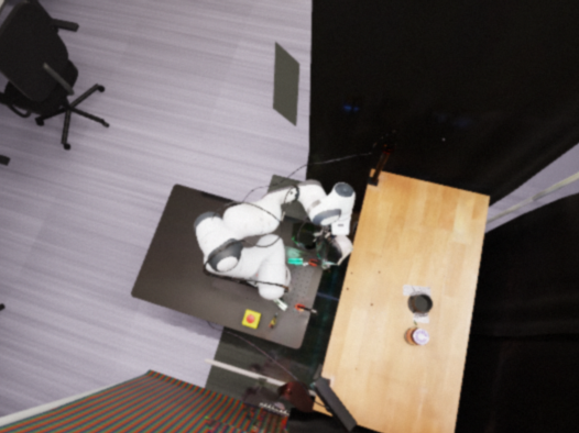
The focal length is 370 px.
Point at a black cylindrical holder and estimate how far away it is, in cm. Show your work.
Position in the image: (417, 297)
Opposite edges: (417, 285), (417, 322)
Size in the image = 322 − 285 = 37 px
Real size ≈ 16.7 cm
Depth = focal length × real size / size in the image = 370 × 16.7 / 37 = 167.0 cm
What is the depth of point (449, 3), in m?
0.990
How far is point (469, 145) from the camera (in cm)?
158.5
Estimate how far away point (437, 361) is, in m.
1.672
